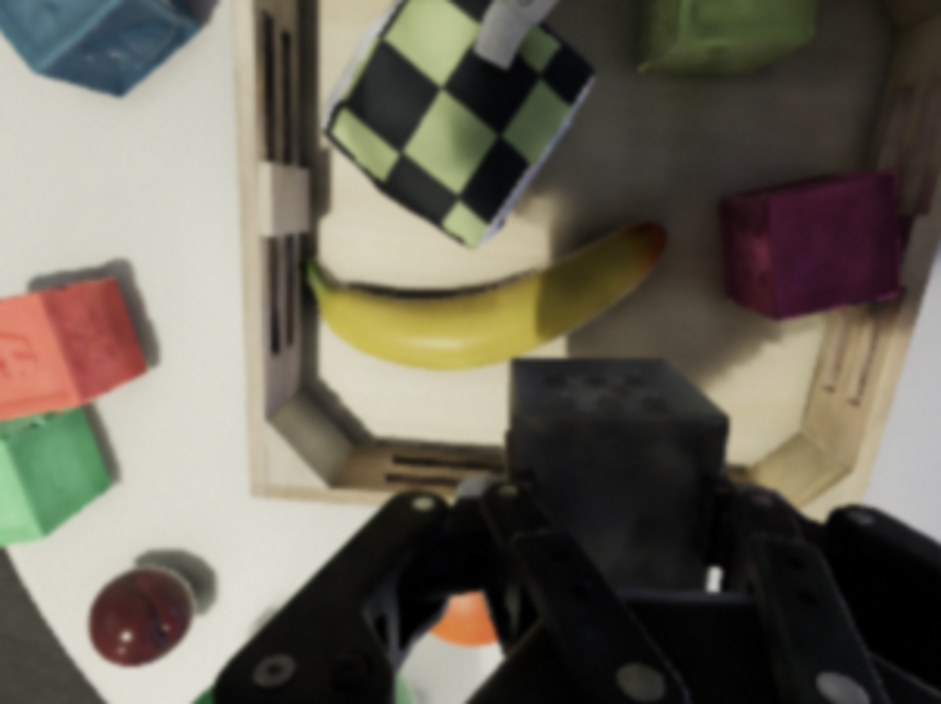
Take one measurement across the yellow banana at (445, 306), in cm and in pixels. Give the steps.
True size ~ 14.9 cm
Endpoints: (324, 319), (632, 287)
Size in the image = sqrt((632 - 324)**2 + (319 - 287)**2) = 310 px
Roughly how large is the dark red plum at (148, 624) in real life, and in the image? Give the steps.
True size ~ 5.4 cm
Endpoints: (106, 582), (174, 650)
Size in the image = sqrt((174 - 106)**2 + (650 - 582)**2) = 96 px
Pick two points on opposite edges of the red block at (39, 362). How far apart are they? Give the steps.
True size ~ 5.4 cm
Endpoints: (25, 293), (49, 410)
Size in the image = sqrt((49 - 25)**2 + (410 - 293)**2) = 119 px
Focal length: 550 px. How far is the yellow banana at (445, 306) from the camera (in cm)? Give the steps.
Depth = focal length * true size / size in the image = 550 * 14.9 / 310 = 26.4 cm
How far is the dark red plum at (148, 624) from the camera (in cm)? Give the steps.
Depth = focal length * true size / size in the image = 550 * 5.4 / 96 = 30.9 cm
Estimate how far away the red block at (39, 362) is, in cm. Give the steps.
Depth = focal length * true size / size in the image = 550 * 5.4 / 119 = 25.0 cm
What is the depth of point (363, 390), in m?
0.30
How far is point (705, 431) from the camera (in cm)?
13.8
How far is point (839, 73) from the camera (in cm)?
26.2
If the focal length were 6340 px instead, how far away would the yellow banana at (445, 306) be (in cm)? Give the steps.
Depth = focal length * true size / size in the image = 6340 * 14.9 / 310 = 304.7 cm
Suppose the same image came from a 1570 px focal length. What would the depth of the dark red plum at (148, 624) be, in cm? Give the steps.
Depth = focal length * true size / size in the image = 1570 * 5.4 / 96 = 88.3 cm
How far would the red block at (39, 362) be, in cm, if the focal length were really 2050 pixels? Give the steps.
Depth = focal length * true size / size in the image = 2050 * 5.4 / 119 = 93.0 cm
